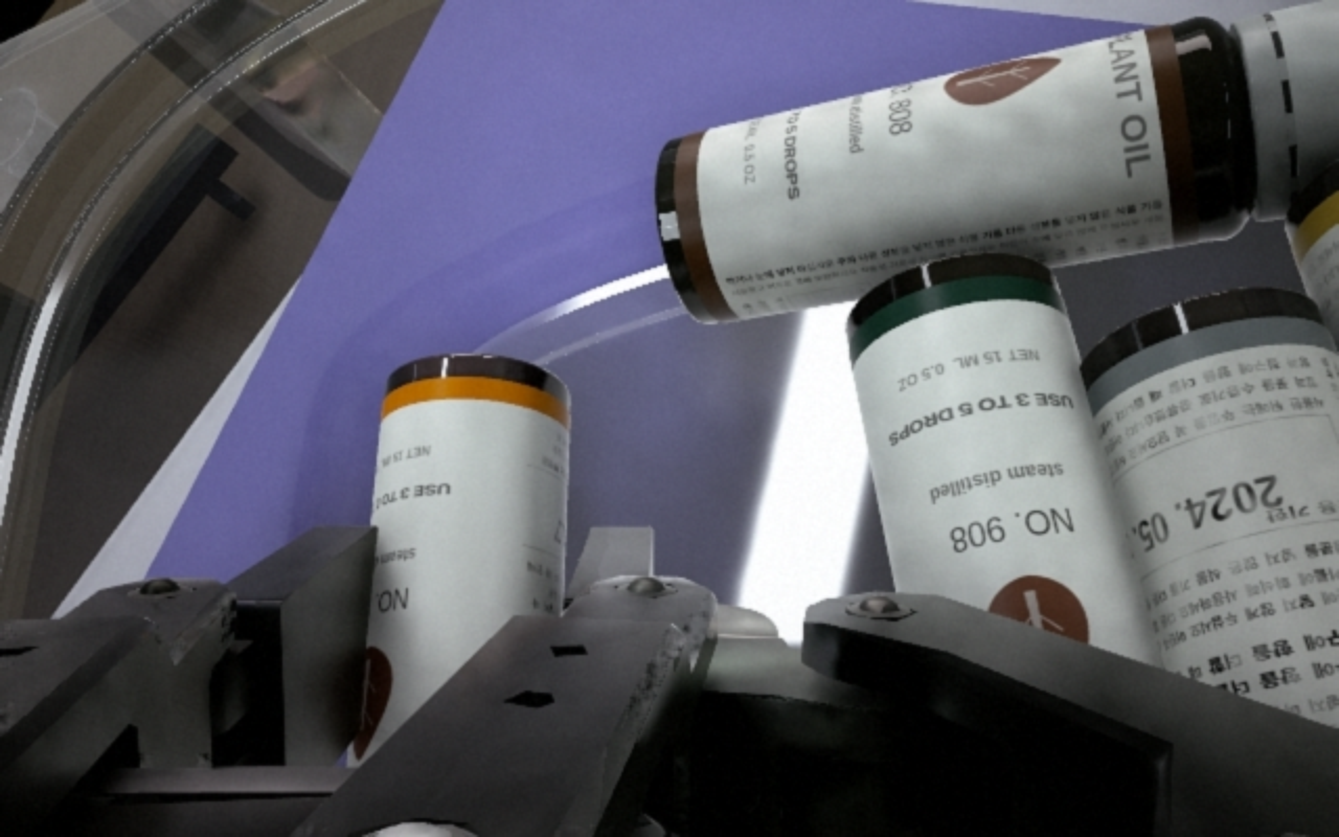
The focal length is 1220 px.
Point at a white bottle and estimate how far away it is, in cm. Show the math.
Pixel: (961, 155)
Endpoints: (657, 220), (1294, 114)
Size in the image = √((1294 - 657)² + (220 - 114)²) = 646 px
True size ≈ 6.7 cm
Distance from the camera = focal length · true size / size in the image = 1220 · 6.7 / 646 = 12.7 cm
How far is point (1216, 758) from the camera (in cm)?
6.4
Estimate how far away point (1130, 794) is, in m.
0.07
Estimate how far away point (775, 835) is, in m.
0.09
